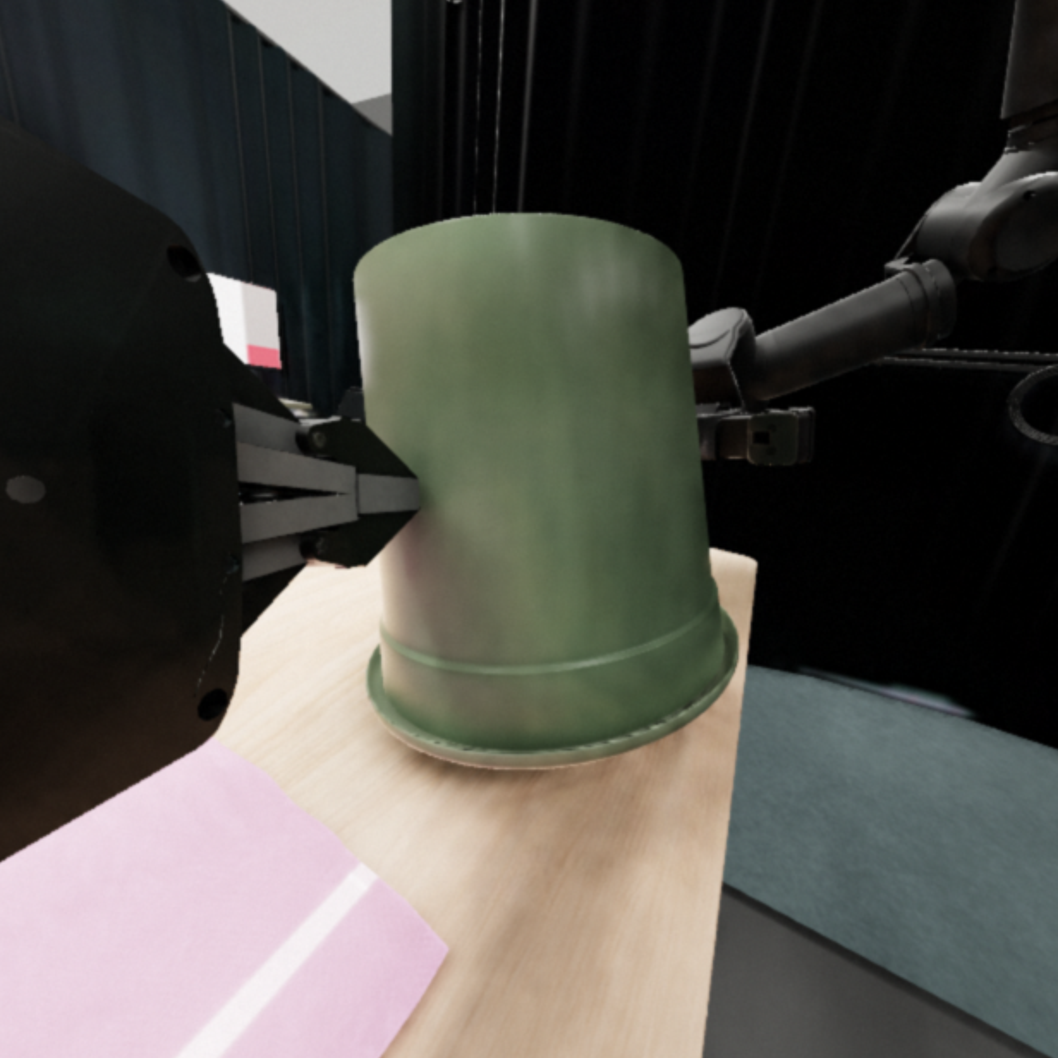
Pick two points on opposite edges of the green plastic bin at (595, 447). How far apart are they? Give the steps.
Real span ≈ 19.9 cm
Opposite edges: (539, 213), (554, 767)
Apparent span = √((554 − 539)² + (767 − 213)²) = 554 px
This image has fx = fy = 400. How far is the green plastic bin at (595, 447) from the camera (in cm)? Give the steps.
Distance from the camera = focal length × real span ÷ apparent span = 400 × 19.9 ÷ 554 = 14.4 cm
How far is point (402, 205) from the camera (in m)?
1.467
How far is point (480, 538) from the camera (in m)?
0.151
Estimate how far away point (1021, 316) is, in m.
1.009
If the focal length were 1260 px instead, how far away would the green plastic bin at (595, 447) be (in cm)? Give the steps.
Distance from the camera = focal length × real span ÷ apparent span = 1260 × 19.9 ÷ 554 = 45.3 cm
